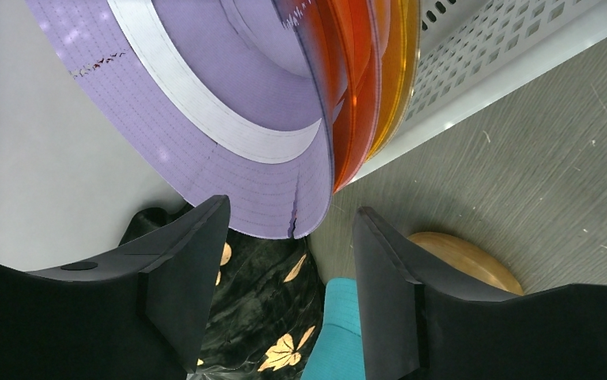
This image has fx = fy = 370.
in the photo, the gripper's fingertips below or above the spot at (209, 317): Above.
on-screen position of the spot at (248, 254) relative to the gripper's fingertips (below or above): Below.
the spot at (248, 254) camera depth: 54.9 cm.
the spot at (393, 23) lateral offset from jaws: 4.0 cm to the right.
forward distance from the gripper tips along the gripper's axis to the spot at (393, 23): 7.5 cm.
